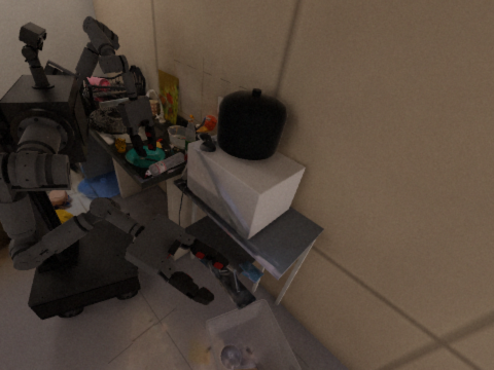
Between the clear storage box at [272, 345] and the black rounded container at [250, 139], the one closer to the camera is the black rounded container.
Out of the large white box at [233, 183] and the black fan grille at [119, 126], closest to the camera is the large white box.
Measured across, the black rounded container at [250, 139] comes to 30 cm.
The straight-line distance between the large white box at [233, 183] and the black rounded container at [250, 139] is 20 cm.
